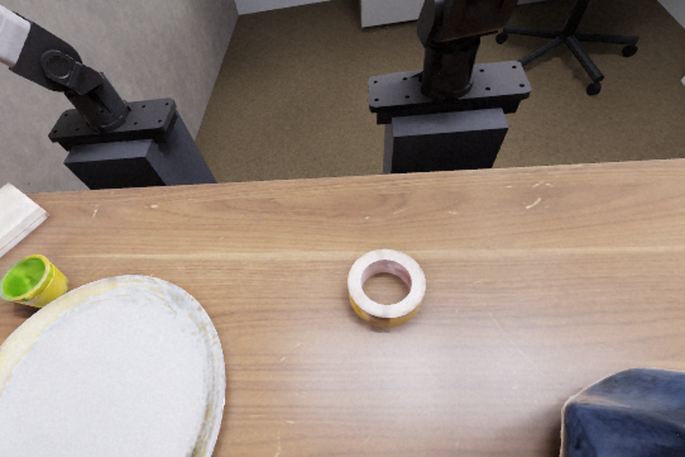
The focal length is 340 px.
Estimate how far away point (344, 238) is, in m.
0.374
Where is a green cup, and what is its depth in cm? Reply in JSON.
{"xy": [29, 270], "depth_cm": 38.8}
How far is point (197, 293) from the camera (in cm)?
36.7
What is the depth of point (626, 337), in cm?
28.2
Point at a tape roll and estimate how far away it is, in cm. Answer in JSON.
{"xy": [396, 312], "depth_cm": 29.6}
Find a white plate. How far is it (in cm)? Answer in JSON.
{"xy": [103, 427], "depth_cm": 30.7}
